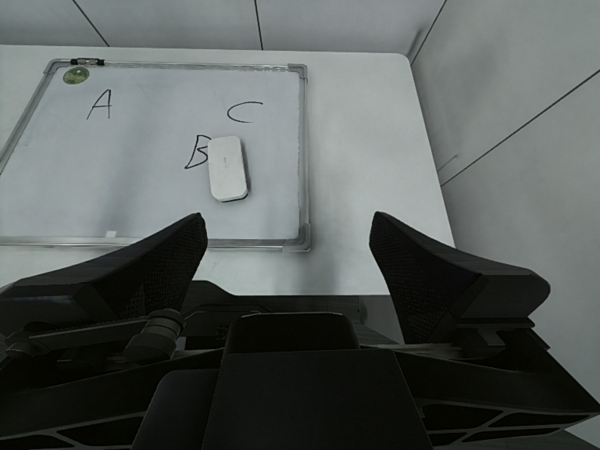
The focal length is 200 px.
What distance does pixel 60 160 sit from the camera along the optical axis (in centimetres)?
38.1

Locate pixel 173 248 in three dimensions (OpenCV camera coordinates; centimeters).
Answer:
(-5.7, 1.0, 8.9)

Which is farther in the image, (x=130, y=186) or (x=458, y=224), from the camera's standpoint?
(x=458, y=224)

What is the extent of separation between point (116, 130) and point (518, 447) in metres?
1.819

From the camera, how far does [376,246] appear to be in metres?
0.117

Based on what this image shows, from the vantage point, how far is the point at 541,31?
0.853 ft

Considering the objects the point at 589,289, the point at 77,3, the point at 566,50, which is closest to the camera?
the point at 589,289

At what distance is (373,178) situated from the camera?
401mm

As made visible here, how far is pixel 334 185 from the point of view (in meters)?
0.394

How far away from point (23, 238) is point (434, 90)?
0.860 m

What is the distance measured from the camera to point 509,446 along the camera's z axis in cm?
86.0

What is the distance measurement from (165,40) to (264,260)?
24.96 inches

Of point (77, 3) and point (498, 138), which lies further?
point (77, 3)

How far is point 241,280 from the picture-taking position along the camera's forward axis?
0.334 metres

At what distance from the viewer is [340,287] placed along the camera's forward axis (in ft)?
1.098

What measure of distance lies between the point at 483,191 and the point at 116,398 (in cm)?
47.3

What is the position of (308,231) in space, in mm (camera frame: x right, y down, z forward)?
(16, 12, 343)
